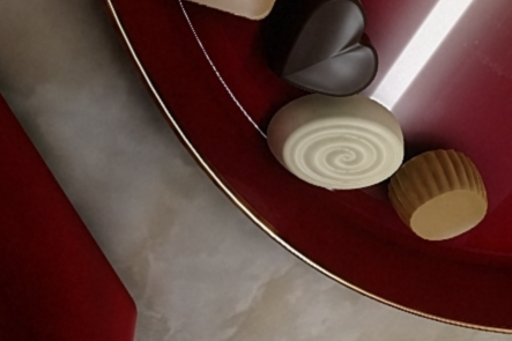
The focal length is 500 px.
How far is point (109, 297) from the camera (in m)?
0.163
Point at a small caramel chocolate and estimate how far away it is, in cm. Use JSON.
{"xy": [424, 188], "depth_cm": 13.7}
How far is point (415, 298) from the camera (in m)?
0.153
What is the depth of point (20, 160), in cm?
13.7
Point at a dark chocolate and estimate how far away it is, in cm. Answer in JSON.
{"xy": [303, 51], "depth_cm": 11.9}
